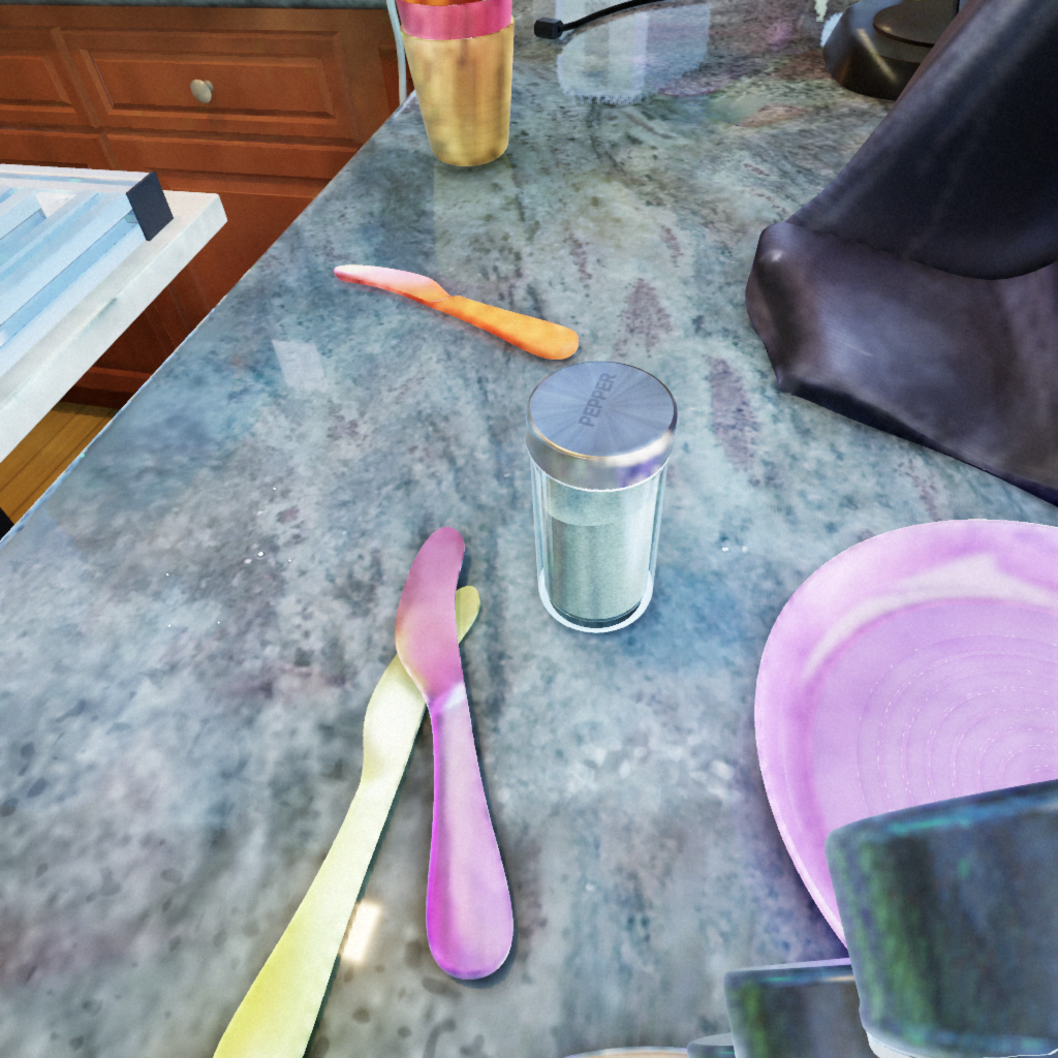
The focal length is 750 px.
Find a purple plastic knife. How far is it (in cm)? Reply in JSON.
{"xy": [429, 644], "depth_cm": 26.8}
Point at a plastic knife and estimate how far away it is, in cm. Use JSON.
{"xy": [284, 1022], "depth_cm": 19.5}
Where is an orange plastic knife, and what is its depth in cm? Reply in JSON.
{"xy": [535, 342], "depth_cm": 38.9}
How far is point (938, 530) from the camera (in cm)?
27.2
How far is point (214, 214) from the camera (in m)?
0.637
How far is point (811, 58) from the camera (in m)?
0.669
